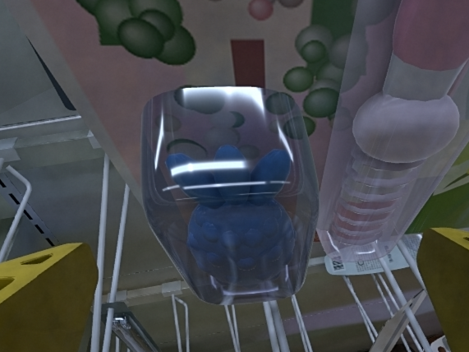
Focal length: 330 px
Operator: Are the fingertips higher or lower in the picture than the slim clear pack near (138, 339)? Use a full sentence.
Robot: In the picture, the fingertips appear higher than the slim clear pack near (138, 339).
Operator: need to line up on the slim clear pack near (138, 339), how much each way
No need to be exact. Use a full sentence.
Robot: Getting the TCP in line with the slim clear pack near (138, 339) takes 0.09 m to the left and 0.19 m down.
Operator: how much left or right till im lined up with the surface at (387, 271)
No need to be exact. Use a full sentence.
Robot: To line the gripper up with the surface at (387, 271), it needs to move 0.11 m to the right.
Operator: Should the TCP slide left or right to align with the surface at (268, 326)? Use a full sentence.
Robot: To line up with the surface at (268, 326), the gripper must shift right.
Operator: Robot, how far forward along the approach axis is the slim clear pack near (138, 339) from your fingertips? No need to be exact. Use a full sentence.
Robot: The approach-axis offset between the TCP and the slim clear pack near (138, 339) is 0.10 m.
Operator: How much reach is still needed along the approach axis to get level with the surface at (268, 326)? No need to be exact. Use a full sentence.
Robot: Only counting the approach direction, the surface at (268, 326) is forward of the fingertip plane by 0.07 m.
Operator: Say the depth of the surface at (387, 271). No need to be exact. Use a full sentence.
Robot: The surface at (387, 271) has a depth from the camera of 0.25 m.
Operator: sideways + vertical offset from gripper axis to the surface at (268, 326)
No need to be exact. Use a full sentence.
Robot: To line the gripper up with the surface at (268, 326) in its own frame, it should move 0.02 m to the right and 0.14 m down.
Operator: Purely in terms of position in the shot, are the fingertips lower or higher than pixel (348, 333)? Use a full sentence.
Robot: The fingertips are higher in the shot.
